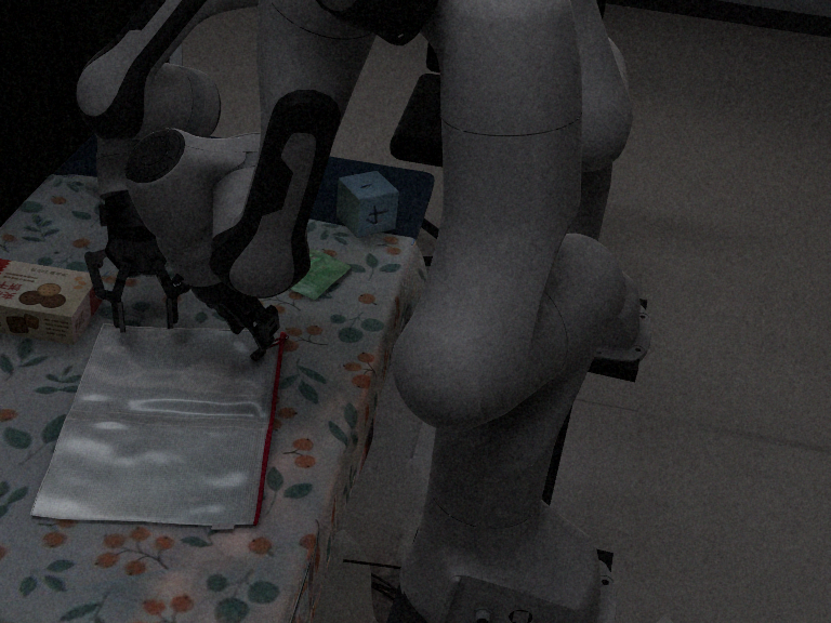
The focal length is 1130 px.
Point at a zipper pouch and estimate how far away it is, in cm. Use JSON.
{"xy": [168, 390], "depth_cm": 138.0}
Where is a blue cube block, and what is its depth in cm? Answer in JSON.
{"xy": [378, 213], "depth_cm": 170.3}
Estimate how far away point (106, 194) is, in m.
1.398
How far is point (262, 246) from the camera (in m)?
1.089
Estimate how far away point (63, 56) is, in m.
2.041
